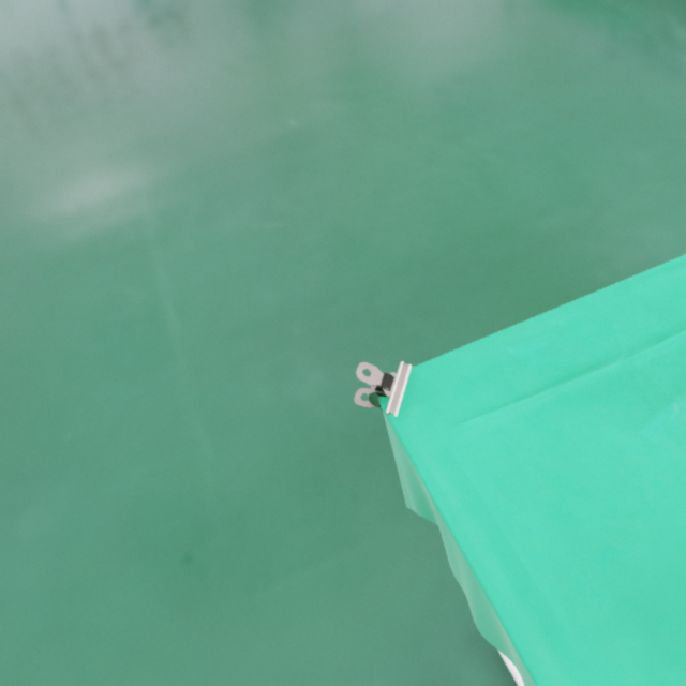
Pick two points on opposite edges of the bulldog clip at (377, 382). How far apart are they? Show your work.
Physical size ≈ 5.8 cm
Edges: (357, 376), (405, 390)
Size in pixels = √((405 − 357)² + (390 − 376)²) = 50 px
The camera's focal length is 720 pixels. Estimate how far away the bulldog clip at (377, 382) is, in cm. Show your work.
Distance from the camera = focal length × physical size ÷ size in pixels = 720 × 5.8 ÷ 50 = 83.5 cm
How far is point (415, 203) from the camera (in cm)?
229.8
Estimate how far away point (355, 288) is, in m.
2.051
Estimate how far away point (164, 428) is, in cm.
179.7
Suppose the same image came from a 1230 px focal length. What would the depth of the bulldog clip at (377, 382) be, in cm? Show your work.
Distance from the camera = focal length × physical size ÷ size in pixels = 1230 × 5.8 ÷ 50 = 142.7 cm
